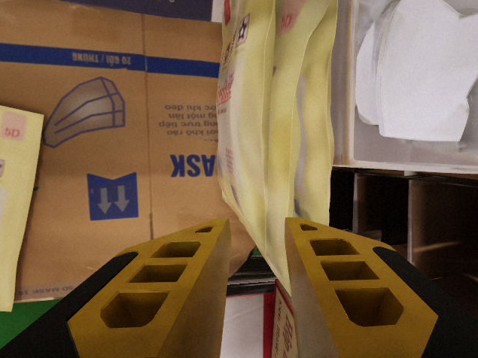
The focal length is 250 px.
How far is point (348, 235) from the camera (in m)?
0.08
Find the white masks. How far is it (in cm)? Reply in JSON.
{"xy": [448, 56], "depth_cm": 22.2}
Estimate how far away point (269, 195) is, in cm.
17.5
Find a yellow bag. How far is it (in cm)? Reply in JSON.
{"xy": [248, 195], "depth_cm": 17.7}
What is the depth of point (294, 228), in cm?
8.2
